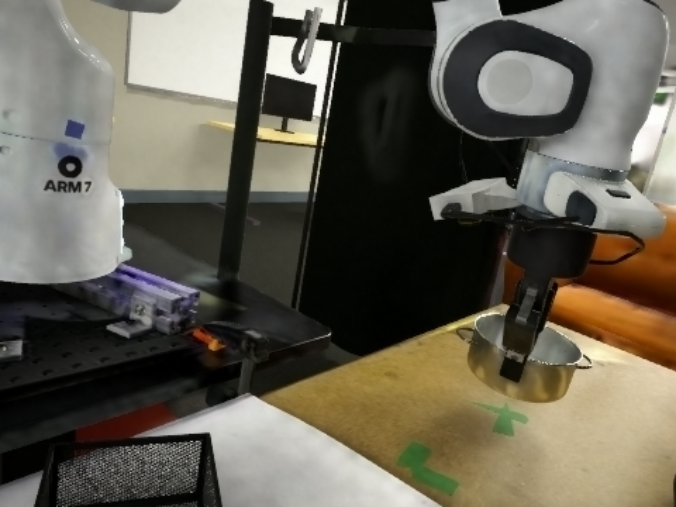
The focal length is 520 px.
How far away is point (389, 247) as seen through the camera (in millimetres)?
2026

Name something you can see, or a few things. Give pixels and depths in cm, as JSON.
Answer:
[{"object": "black mesh box", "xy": [55, 449], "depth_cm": 34.6}, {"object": "silver bowl", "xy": [483, 359], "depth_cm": 54.3}]

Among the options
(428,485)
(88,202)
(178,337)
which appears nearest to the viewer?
(428,485)

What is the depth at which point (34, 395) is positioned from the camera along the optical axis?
0.478 meters

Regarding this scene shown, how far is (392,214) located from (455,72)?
160.4 cm

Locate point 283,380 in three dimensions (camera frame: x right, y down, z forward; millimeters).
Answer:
(-204, 486, 1981)

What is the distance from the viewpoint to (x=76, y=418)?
47.1 centimetres

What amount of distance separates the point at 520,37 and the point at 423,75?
155.9 cm

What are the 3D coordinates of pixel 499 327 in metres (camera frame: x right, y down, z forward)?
(0.199, 0.091, 0.621)

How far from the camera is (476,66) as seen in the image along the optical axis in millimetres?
380

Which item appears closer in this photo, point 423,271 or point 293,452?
point 293,452

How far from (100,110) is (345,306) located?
66.95 inches

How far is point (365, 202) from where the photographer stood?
6.726ft

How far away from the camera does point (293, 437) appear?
474mm

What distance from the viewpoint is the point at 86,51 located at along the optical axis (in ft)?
1.659

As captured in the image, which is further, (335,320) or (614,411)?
(335,320)

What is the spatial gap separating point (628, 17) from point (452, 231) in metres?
1.506

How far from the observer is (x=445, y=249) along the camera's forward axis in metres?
1.881
